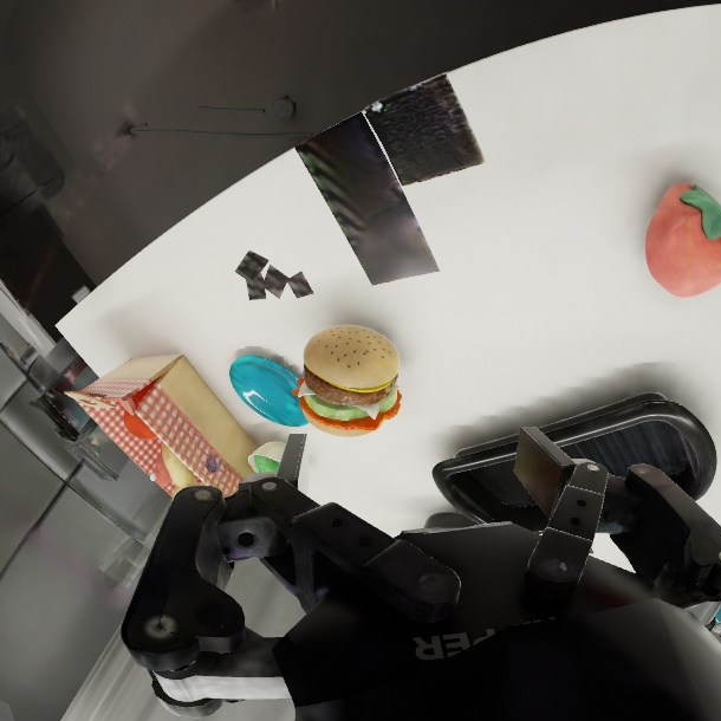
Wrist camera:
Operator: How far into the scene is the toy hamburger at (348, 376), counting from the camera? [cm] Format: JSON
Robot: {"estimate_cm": 25.8}
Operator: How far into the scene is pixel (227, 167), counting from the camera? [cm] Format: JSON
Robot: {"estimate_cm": 112.0}
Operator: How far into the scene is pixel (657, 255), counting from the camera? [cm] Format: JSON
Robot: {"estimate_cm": 15.4}
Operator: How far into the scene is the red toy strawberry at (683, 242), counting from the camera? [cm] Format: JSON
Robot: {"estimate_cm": 13.3}
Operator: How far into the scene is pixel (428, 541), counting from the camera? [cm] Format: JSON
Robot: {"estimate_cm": 9.0}
